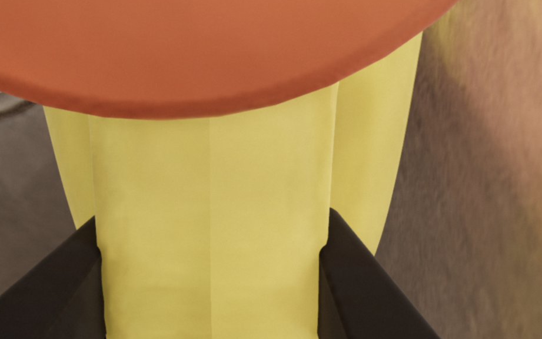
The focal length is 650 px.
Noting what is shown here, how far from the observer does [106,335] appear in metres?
0.068

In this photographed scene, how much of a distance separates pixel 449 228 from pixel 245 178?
0.131 m

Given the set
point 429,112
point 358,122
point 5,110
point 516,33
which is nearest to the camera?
point 358,122

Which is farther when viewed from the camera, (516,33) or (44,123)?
(44,123)

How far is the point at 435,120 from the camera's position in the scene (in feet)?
0.647

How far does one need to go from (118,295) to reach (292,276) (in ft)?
0.057

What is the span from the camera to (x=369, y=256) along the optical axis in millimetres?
64

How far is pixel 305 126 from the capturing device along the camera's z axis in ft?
0.212

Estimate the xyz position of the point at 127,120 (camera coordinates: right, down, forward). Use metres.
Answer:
(-0.014, -0.005, 0.064)

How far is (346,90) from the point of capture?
93 mm

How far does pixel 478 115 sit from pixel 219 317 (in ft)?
0.382

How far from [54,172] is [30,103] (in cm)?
4.3

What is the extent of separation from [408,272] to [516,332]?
8.6cm

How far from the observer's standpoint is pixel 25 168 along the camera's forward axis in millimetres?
345

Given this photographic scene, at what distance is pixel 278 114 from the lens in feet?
0.211

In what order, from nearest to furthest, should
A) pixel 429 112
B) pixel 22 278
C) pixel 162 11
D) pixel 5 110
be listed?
pixel 162 11 → pixel 22 278 → pixel 429 112 → pixel 5 110

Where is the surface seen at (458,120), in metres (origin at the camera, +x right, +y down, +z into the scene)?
(0.051, -0.013, 0.177)

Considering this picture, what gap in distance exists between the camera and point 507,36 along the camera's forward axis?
14.7cm

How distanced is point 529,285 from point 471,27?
0.229 ft

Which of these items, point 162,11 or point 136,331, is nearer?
point 162,11

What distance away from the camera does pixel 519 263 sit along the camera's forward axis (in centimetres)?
13.8

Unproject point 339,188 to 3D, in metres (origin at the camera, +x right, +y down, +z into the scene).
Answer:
(0.011, 0.003, 0.105)
